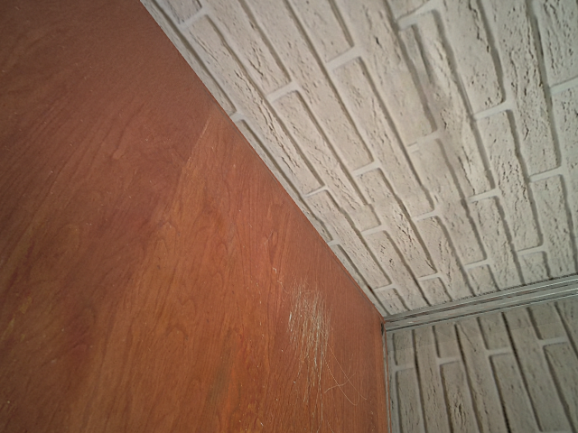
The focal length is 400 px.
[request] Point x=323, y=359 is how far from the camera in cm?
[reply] 59.2 centimeters
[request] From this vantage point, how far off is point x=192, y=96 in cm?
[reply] 51.0 centimeters
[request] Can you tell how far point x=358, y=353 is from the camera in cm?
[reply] 71.1 centimeters
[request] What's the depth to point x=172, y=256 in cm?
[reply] 38.9 centimeters
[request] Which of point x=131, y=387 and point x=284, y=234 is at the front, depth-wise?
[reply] Point x=131, y=387
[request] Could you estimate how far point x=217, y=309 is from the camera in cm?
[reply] 42.1 centimeters
